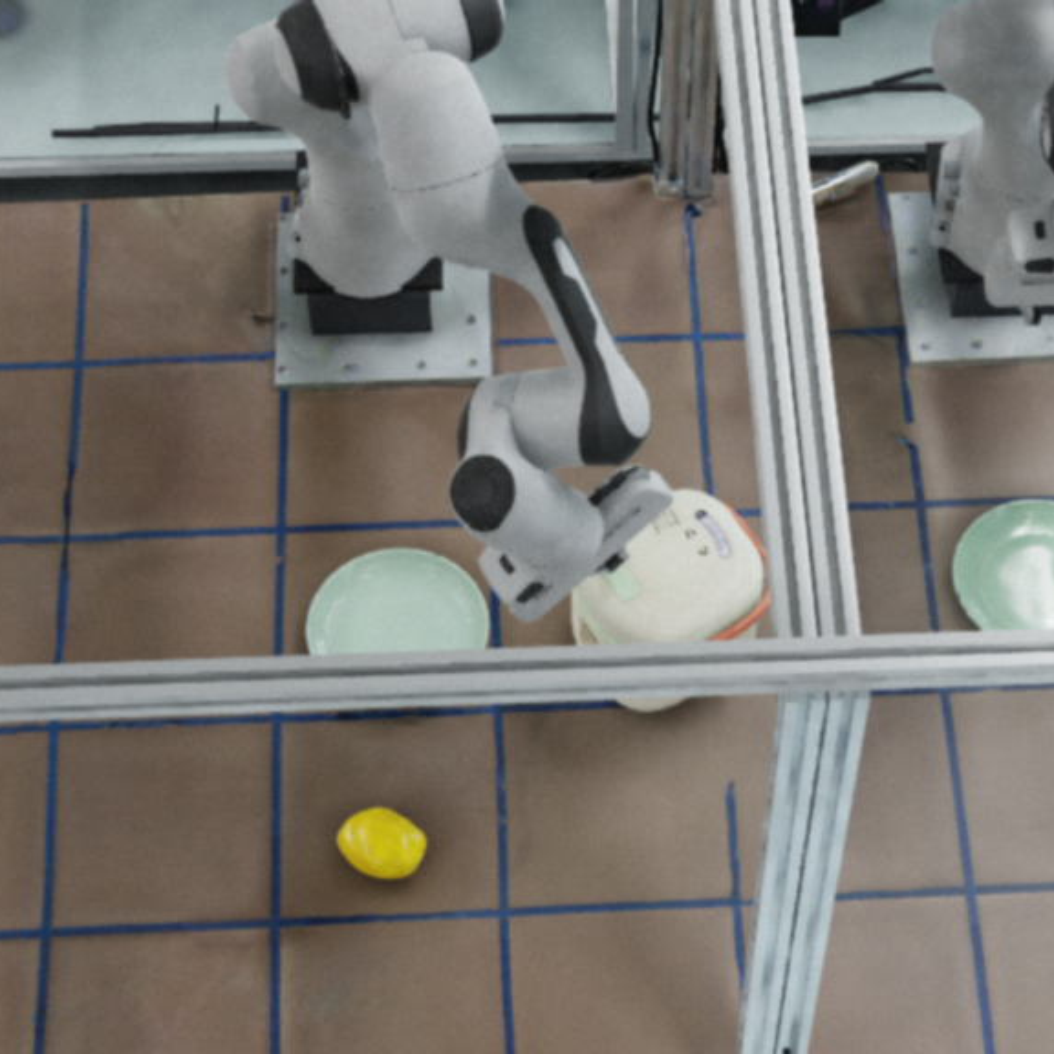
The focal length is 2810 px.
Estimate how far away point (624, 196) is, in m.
3.418
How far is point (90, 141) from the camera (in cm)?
434.3
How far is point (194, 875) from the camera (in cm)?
293.1
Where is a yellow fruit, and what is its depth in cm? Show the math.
Position in the image: (366, 831)
Edge pixels: (345, 822), (416, 865)
Apparent size = √((416 − 345)² + (865 − 822)²) = 83 px
Real size ≈ 8.9 cm
Depth = focal length × real size ÷ apparent size = 2810 × 8.9 ÷ 83 = 301.3 cm
